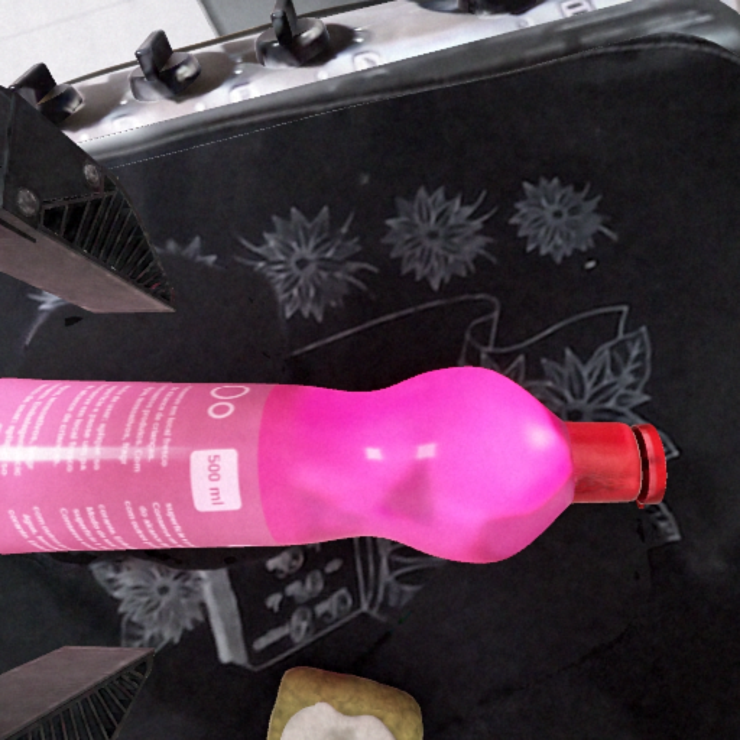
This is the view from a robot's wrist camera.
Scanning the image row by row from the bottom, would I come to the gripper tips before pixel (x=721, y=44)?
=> yes
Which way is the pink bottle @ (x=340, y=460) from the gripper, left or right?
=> right
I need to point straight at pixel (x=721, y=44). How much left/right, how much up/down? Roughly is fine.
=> right by 20cm and up by 16cm
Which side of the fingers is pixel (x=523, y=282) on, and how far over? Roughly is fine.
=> right by 12cm
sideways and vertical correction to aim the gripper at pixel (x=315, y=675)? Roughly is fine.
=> right by 3cm and down by 8cm
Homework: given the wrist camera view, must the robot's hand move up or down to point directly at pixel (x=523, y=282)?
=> up
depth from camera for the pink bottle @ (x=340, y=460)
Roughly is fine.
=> roughly 20cm
